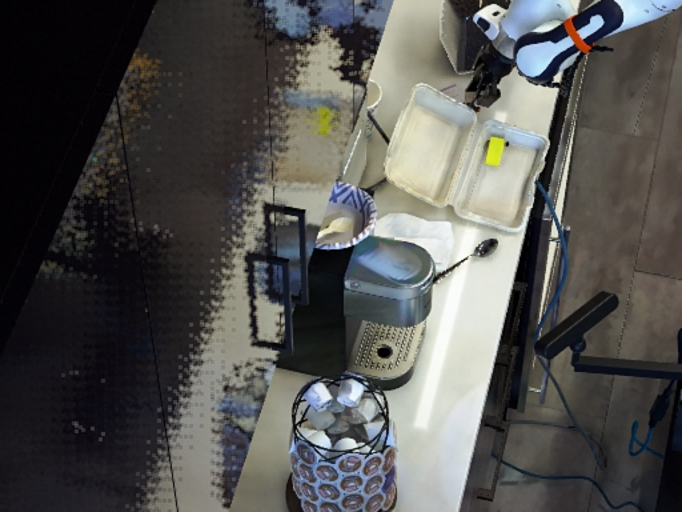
Along the camera's viewing axis, the coffee pod holder seen at [328, 456] is ten feet out.
Along the camera's viewing axis, the yellow block seen at [494, 147] is twelve feet out.
Along the camera's viewing axis, the point at [518, 496] is fourteen feet out.
Along the camera's viewing axis, the white foam clamshell container seen at [440, 142] is twelve feet out.
Along the camera's viewing axis, the cable seen at [525, 422] is fourteen feet out.
Along the camera's viewing axis, the point at [453, 375] is eleven feet out.
The distance from the cable seen at [525, 422] to the coffee pod holder seen at [328, 456] is five feet.
The distance from the yellow block seen at [494, 147] to the point at [518, 496] is three feet.
